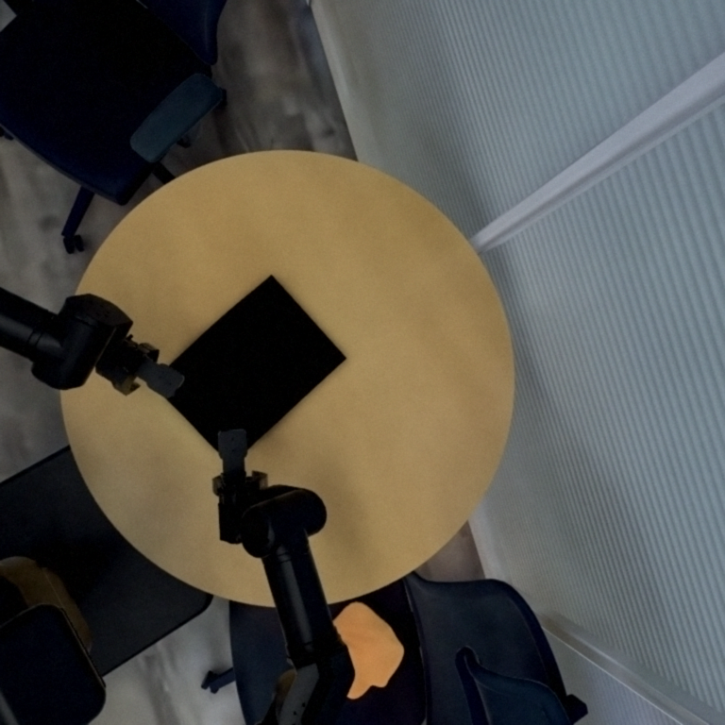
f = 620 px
<question>is the surface at <245, 704> closer than 3 meters to the camera
A: No B: Yes</question>
<answer>B: Yes</answer>
<question>is the surface at <465, 663> closer than 2.3 meters to the camera
A: No B: Yes</question>
<answer>B: Yes</answer>
<question>is the surface at <23, 187> closer than 4 meters to the camera
A: No B: Yes</question>
<answer>B: Yes</answer>
<question>is the surface at <471, 561> closer than 0.96 meters to the camera
A: Yes B: No</question>
<answer>B: No</answer>
<question>is the surface at <126, 347> closer than 0.51 meters to the camera
A: No B: Yes</question>
<answer>A: No</answer>
<question>is the surface at <196, 598> closer than 1 meter to the camera
A: No B: Yes</question>
<answer>A: No</answer>
<question>How far back from the lens is the surface at <263, 140>?
A: 2.14 meters B: 1.19 meters C: 3.87 meters</question>
<answer>A: 2.14 meters</answer>
<question>The surface at <126, 347> to the surface at <23, 187>, how far?
A: 1.34 meters B: 2.27 meters</question>
<answer>A: 1.34 meters</answer>
